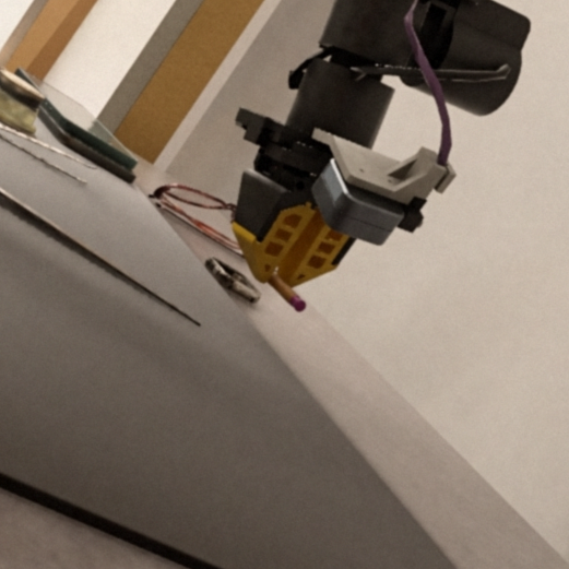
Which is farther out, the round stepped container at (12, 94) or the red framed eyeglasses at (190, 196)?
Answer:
The red framed eyeglasses.
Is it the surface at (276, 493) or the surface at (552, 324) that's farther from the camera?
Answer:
The surface at (552, 324).
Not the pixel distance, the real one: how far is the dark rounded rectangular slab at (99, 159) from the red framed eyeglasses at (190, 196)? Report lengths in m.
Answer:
About 0.088 m.
